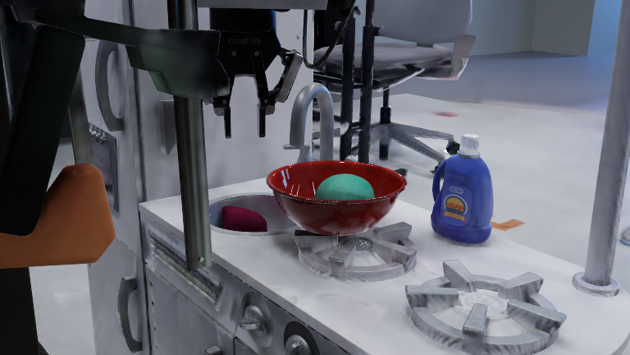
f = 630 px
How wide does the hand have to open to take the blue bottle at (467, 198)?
Width-wise, the blue bottle at (467, 198) comes in at 7.3 centimeters.

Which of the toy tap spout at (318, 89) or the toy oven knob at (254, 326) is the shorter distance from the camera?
The toy tap spout at (318, 89) and the toy oven knob at (254, 326) differ in depth, and the closer of them is the toy oven knob.

